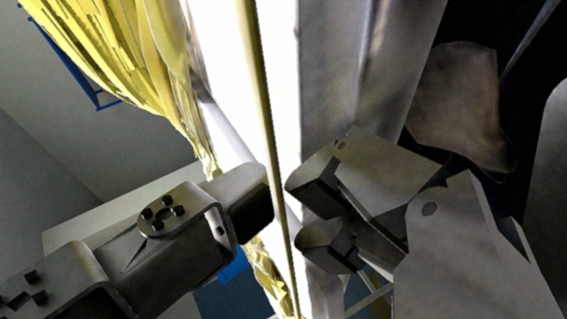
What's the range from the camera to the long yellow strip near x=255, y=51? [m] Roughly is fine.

0.07 metres

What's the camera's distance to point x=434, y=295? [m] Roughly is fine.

0.06 metres

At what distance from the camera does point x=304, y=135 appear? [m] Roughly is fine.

0.16 metres

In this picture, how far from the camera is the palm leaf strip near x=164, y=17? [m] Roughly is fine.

0.26 metres

